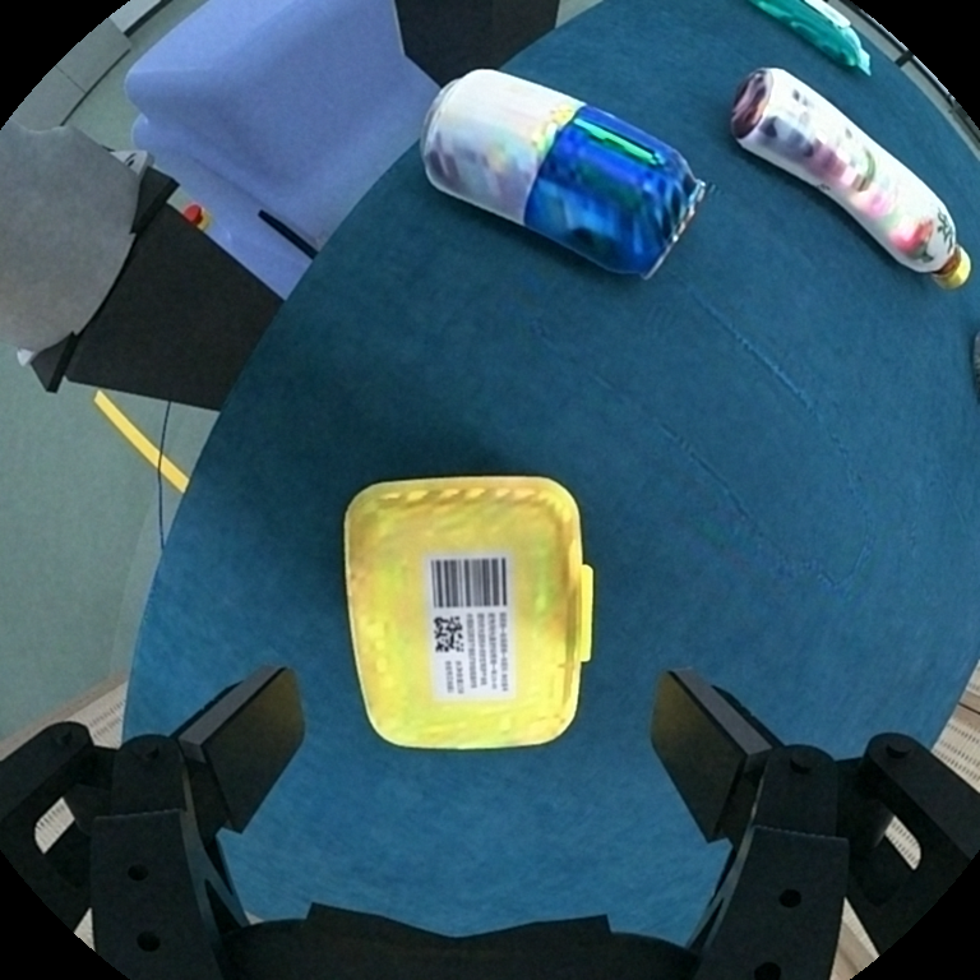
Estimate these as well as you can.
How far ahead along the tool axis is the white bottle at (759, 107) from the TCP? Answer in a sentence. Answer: Along where the gripper points, the separation between its tips and the white bottle at (759, 107) is 0.051 metres.
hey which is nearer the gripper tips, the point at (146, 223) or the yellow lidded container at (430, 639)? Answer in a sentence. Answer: Of the point at (146, 223) and the yellow lidded container at (430, 639), the fingers are closer to the yellow lidded container at (430, 639).
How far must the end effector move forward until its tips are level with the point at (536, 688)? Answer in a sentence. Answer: In the gripper's forward direction, the gap from the tips to the point at (536, 688) measures 0.025 metres.
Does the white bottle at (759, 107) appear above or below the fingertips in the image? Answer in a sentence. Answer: The white bottle at (759, 107) appears above the fingertips in the image.
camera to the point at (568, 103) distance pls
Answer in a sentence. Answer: The range from the camera to the point at (568, 103) is 0.113 metres.
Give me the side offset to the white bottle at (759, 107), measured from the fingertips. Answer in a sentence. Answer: To line the gripper up with the white bottle at (759, 107), it needs to move 0.157 metres right.
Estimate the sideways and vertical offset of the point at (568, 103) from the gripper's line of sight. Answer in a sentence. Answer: You point straight at the point at (568, 103) after moving 0.034 metres right and 0.201 metres up.
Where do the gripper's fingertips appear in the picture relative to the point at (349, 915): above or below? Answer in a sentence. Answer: The gripper's fingertips appear above the point at (349, 915) in the picture.
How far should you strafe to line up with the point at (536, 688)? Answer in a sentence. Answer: Lining my fingers up with the point at (536, 688) takes a sideways move of 0.018 metres right.
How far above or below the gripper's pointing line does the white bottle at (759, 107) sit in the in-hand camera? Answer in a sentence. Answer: In the gripper frame, the vertical correction needed to align with the white bottle at (759, 107) is 0.266 metres up.
